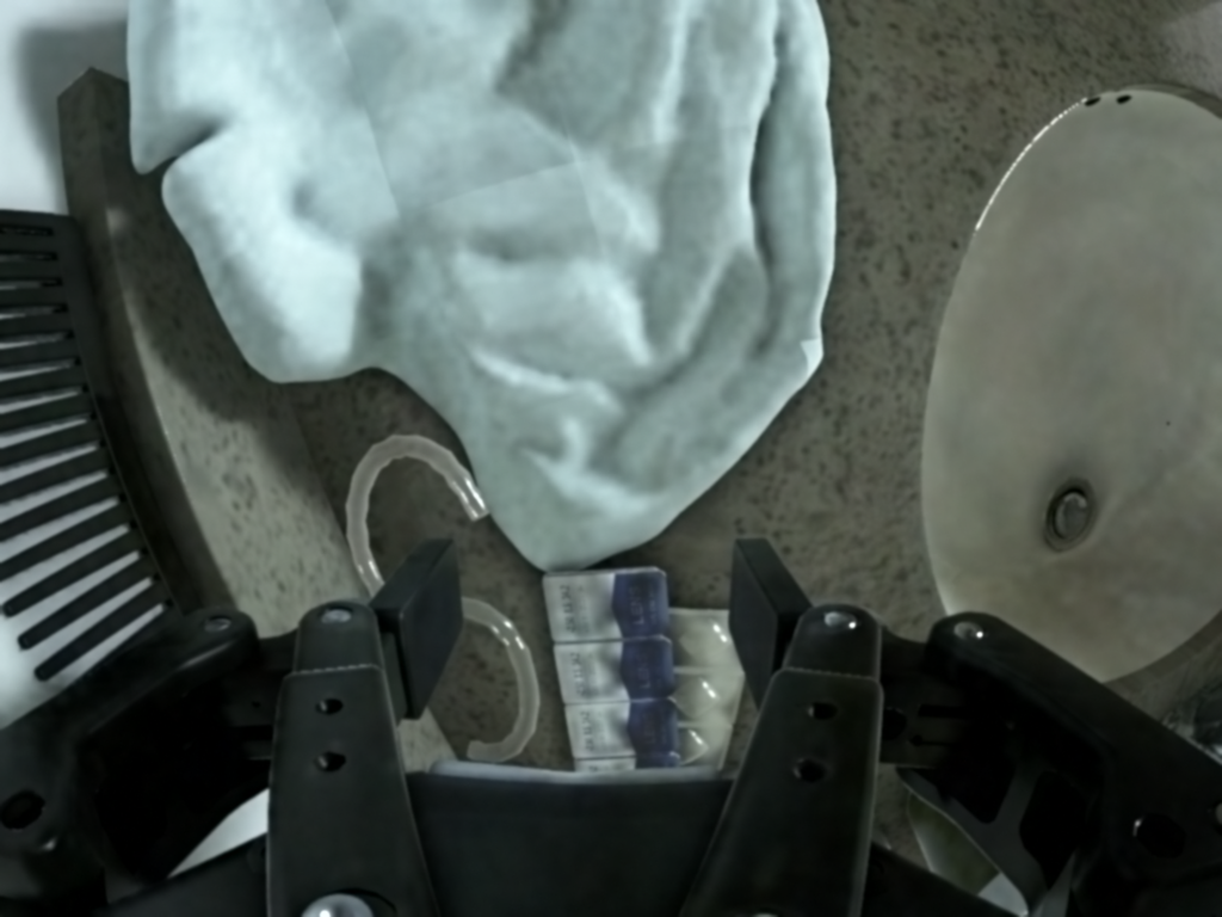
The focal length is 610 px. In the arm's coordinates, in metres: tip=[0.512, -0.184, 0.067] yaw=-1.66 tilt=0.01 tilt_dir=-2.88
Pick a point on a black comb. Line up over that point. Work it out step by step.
Black comb: at (87, 334)
Where the gripper would land: (599, 484)
Offset right in the picture ≈ -0.145 m
Offset up in the picture ≈ 0.059 m
Picture right, in the arm's axes = (cos(yaw), sin(yaw)) = (cos(-1.66), sin(-1.66)) = (-0.089, -0.996)
Picture up, in the arm's axes = (-sin(yaw), cos(yaw)) = (0.996, -0.089)
Move = offset right * picture right + offset up * picture up = -0.145 * (-0.089, -0.996) + 0.059 * (0.996, -0.089) = (0.072, 0.139) m
Goal = tip + move = (0.512, -0.184) + (0.072, 0.139) = (0.584, -0.045) m
Distance to move = sqrt(0.072^2 + 0.139^2) = 0.157 m
Already lined up (within 0.02 m)? 0.157 >= 0.02, so no
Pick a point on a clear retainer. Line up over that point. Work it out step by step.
Clear retainer: at (531, 699)
Where the gripper would land: (599, 484)
Offset right in the picture ≈ -0.029 m
Offset up in the picture ≈ -0.096 m
Picture right, in the arm's axes = (cos(yaw), sin(yaw)) = (cos(-1.66), sin(-1.66)) = (-0.089, -0.996)
Picture up, in the arm's axes = (-sin(yaw), cos(yaw)) = (0.996, -0.089)
Move = offset right * picture right + offset up * picture up = -0.029 * (-0.089, -0.996) + (-0.096) * (0.996, -0.089) = (-0.093, 0.037) m
Goal = tip + move = (0.512, -0.184) + (-0.093, 0.037) = (0.419, -0.147) m
Distance to move = sqrt((-0.093)^2 + 0.037^2) = 0.100 m
Already lined up (within 0.02 m)? 0.100 >= 0.02, so no
